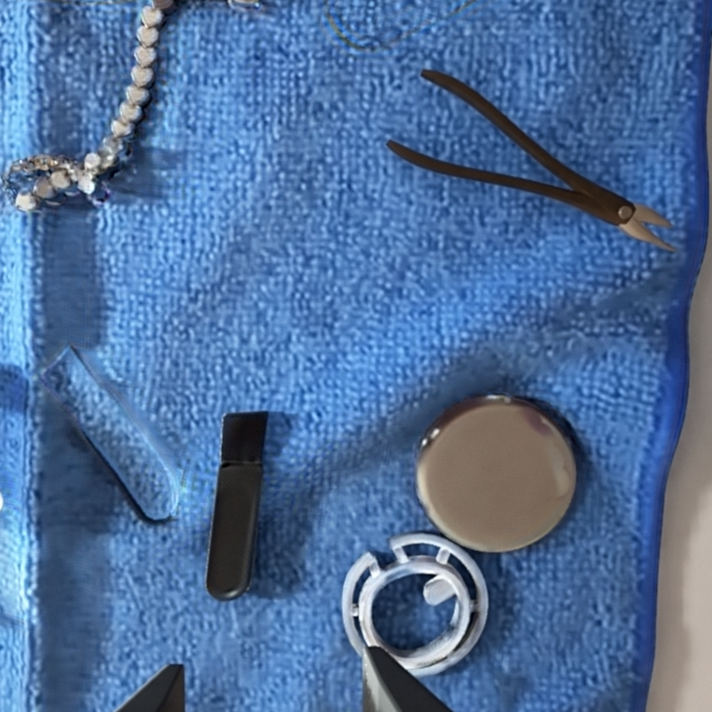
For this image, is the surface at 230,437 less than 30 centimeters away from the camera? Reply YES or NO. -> YES
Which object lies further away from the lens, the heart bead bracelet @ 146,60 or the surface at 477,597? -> the surface at 477,597
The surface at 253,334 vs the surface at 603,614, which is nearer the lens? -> the surface at 253,334
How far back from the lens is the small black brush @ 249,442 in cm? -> 16.7 centimeters
